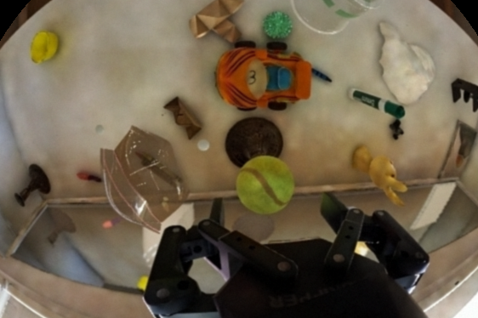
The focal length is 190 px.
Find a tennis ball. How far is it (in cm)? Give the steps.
Location: (255, 188)
Edges: (265, 155), (265, 214)
Apparent span = 214 - 155 = 59 px
Real span ≈ 6.0 cm
Distance from the camera = focal length * real span / apparent span = 190 * 6.0 / 59 = 19.3 cm
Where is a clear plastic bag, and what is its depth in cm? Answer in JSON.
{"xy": [154, 168], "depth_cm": 25.5}
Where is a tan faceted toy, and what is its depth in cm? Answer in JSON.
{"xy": [209, 15], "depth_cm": 16.0}
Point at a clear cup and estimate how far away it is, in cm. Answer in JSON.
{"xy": [321, 8], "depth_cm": 14.8}
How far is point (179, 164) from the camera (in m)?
0.323
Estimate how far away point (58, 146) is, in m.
0.275
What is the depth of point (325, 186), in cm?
36.1
